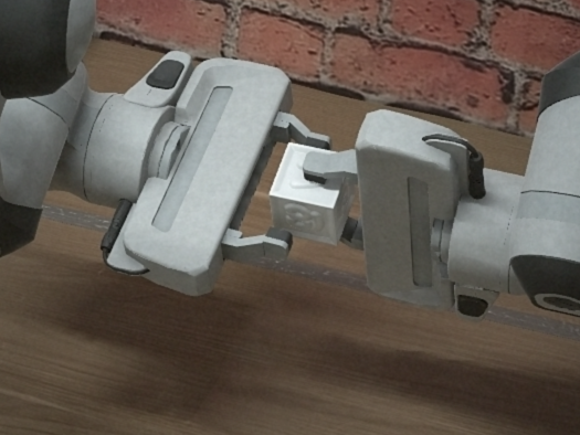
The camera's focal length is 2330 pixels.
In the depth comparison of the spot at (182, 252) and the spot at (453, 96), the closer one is the spot at (182, 252).
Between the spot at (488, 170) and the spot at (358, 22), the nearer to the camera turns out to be the spot at (488, 170).
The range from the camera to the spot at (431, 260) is 6ft.
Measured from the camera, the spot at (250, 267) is 7ft away.
